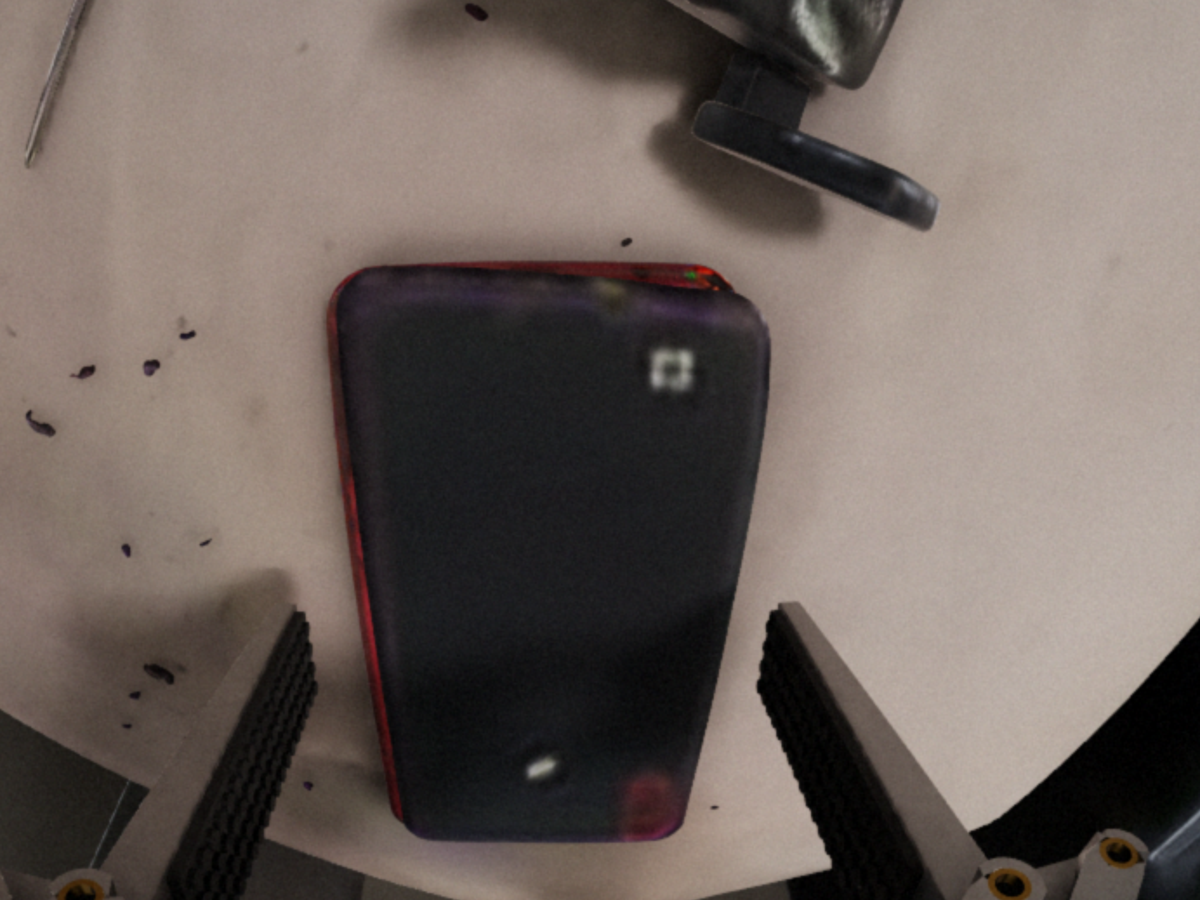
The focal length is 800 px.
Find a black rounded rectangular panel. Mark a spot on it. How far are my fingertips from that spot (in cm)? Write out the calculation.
Where the fingertips would meet: at (537, 617), depth ≈ 17.1 cm
Black rounded rectangular panel: at (575, 610), depth ≈ 17.2 cm
Forward = object depth - fingertip depth = 17.2 - 17.1 = 0.1 cm
Right of the fingertips ≈ 0.9 cm
Down from the fingertips ≈ -0.1 cm
Distance = √(forward² + right² + down²) = √(0.1² + 0.9² + (-0.1)²) = 0.9 cm
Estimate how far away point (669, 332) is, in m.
0.145
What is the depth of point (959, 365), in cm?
16.0
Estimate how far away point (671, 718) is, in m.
0.188
